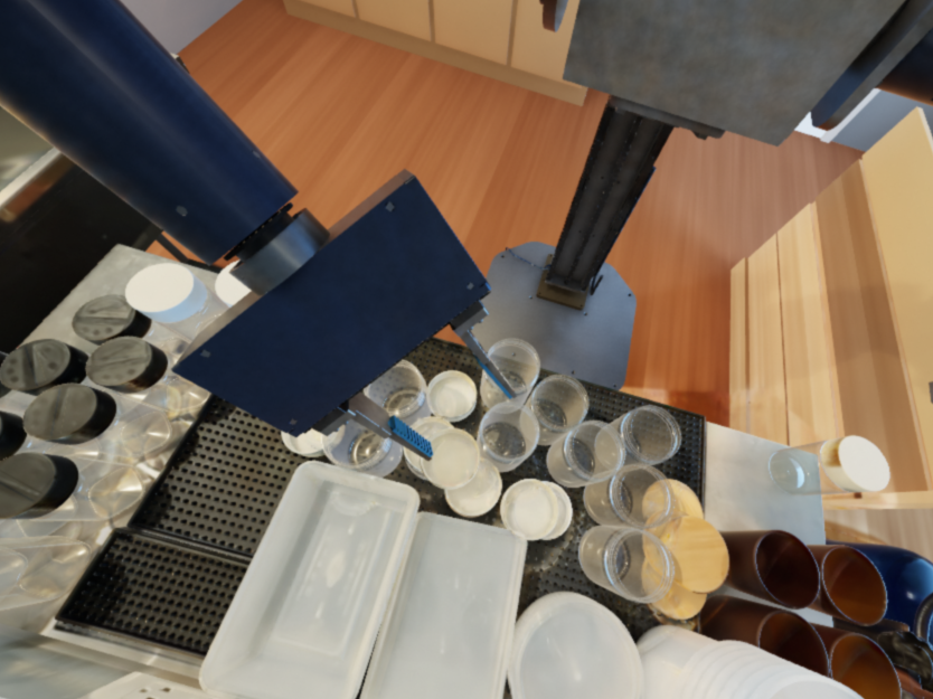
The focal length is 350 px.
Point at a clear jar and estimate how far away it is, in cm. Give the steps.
Location: (115, 481)
Edges: (87, 457), (87, 521)
Size in pixels = 521 − 457 = 64 px
Real size ≈ 6.3 cm
Depth = focal length × real size ÷ size in pixels = 350 × 6.3 ÷ 64 = 34.5 cm
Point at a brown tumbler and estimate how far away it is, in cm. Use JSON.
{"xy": [751, 565], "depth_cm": 34.1}
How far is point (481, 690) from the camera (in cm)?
31.0
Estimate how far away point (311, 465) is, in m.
0.344
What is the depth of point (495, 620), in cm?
33.1
